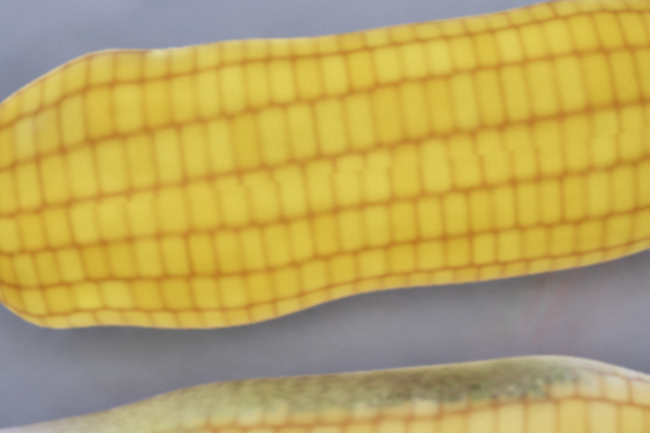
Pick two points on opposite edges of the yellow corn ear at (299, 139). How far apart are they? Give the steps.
Real size ≈ 5.0 cm
Edges: (288, 38), (318, 304)
Size in pixels = √((318 - 288)² + (304 - 38)²) = 268 px
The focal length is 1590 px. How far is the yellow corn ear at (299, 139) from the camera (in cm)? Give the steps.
Depth = focal length · real size / size in pixels = 1590 · 5.0 / 268 = 29.7 cm
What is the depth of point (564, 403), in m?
0.255
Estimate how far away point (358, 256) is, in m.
0.288
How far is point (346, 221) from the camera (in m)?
0.283
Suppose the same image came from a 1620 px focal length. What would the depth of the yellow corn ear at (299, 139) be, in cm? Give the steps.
Depth = focal length · real size / size in pixels = 1620 · 5.0 / 268 = 30.2 cm
